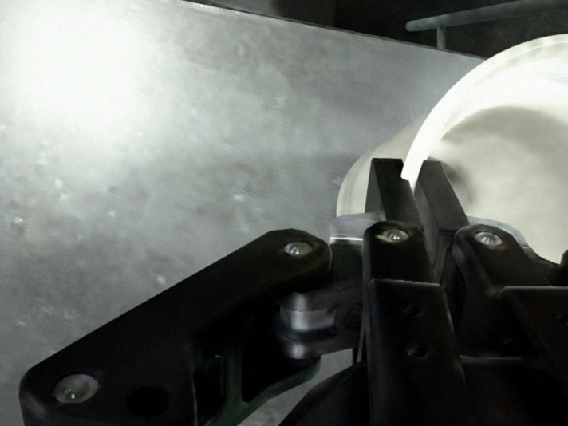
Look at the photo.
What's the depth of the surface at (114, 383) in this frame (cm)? around 8.8cm
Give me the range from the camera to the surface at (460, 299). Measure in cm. around 12.8cm
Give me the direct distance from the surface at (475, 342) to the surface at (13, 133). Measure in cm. around 27.2cm
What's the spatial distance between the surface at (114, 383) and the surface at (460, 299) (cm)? around 6.9cm
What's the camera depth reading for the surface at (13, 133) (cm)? around 32.5cm
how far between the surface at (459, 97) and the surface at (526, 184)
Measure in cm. around 10.5cm
